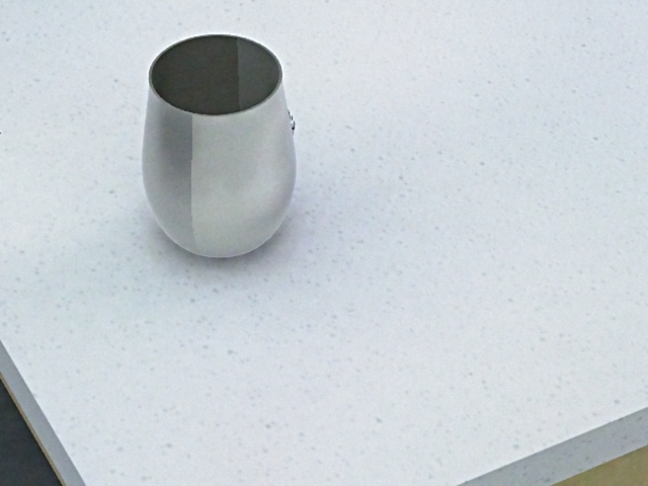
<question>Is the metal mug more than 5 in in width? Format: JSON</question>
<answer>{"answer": false}</answer>
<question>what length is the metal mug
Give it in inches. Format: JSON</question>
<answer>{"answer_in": 4.9}</answer>
